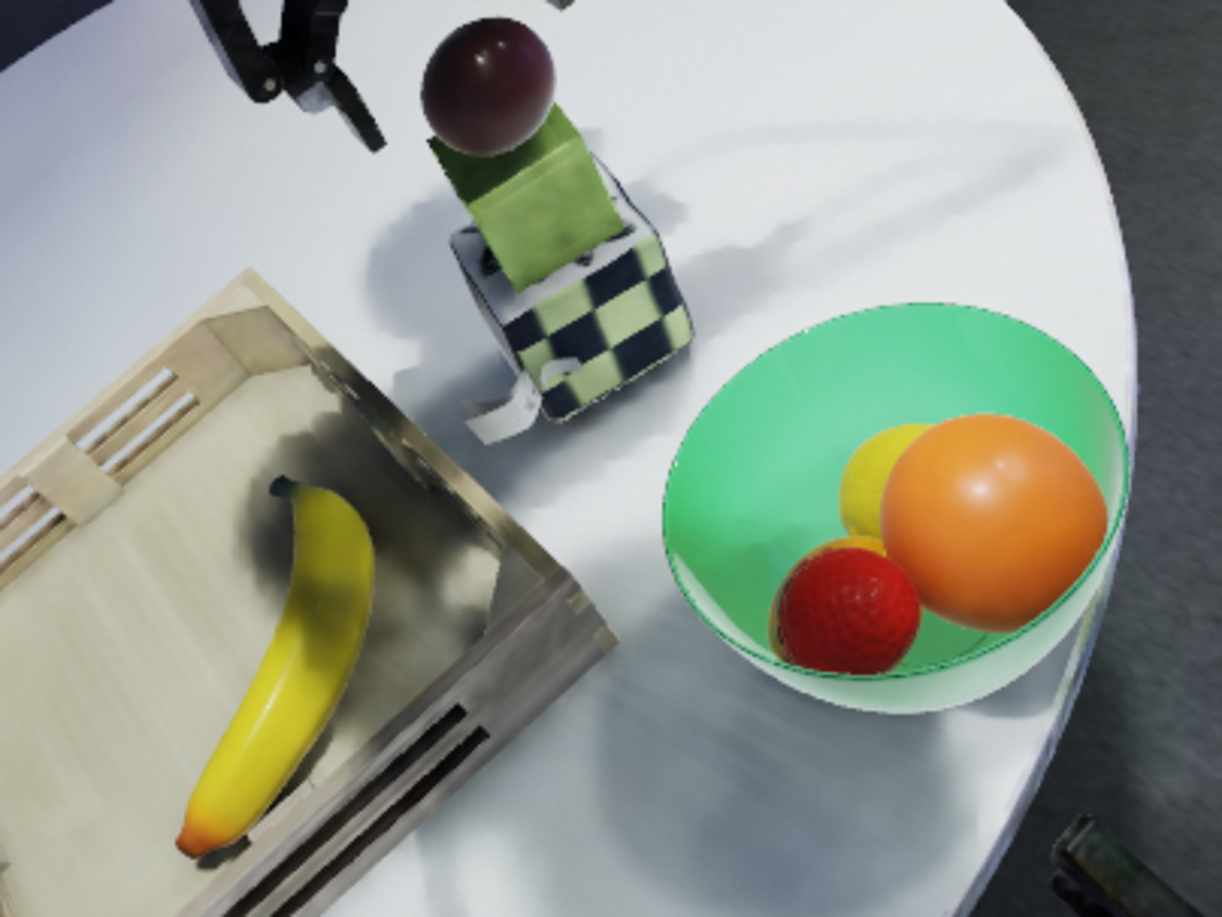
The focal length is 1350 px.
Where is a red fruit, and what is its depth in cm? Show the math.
Pixel: (827, 612)
Endpoints: (777, 611), (919, 611)
Span in pixels = 919 - 777 = 142 px
True span ~ 4.4 cm
Depth = focal length * true span / span in pixels = 1350 * 4.4 / 142 = 41.8 cm
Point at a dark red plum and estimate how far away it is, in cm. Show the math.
Pixel: (500, 68)
Endpoints: (438, 136), (538, 36)
Span in pixels = sqrt((538 - 438)**2 + (136 - 36)**2) = 141 px
True span ~ 5.3 cm
Depth = focal length * true span / span in pixels = 1350 * 5.3 / 141 = 50.7 cm
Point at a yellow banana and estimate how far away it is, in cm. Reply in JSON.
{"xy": [319, 585], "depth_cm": 58.1}
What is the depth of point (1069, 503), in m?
0.407
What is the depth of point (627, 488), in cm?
60.0
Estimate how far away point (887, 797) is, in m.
0.478
